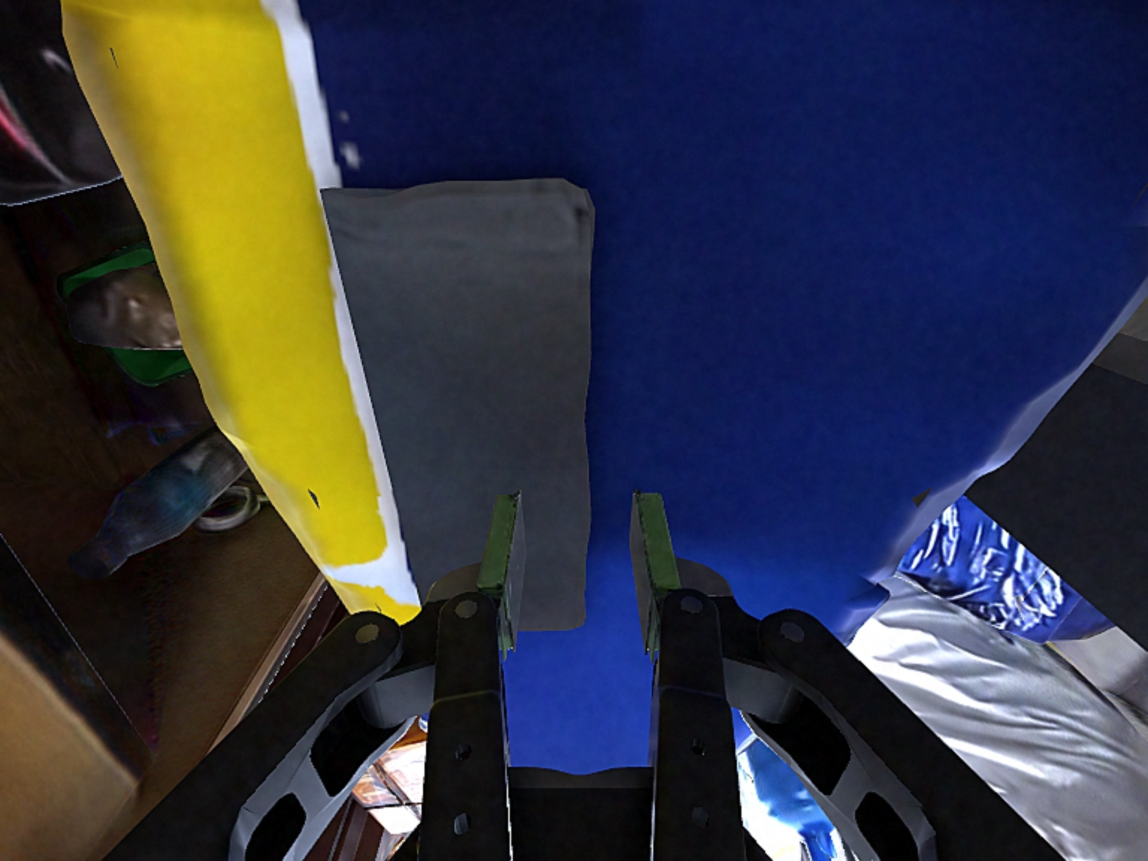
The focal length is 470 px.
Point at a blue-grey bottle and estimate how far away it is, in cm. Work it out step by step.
Pixel: (175, 495)
Edges: (152, 468), (192, 521)
Apparent size = sqrt((192 - 152)**2 + (521 - 468)**2) = 66 px
Physical size ~ 6.5 cm
Distance from the camera = focal length * physical size / apparent size = 470 * 6.5 / 66 = 46.3 cm
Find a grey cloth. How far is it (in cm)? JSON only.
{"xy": [491, 260], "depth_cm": 13.7}
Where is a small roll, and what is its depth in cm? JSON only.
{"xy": [250, 494], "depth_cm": 57.1}
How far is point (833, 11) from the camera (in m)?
0.117
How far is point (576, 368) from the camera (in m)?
0.153
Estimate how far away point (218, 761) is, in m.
0.073
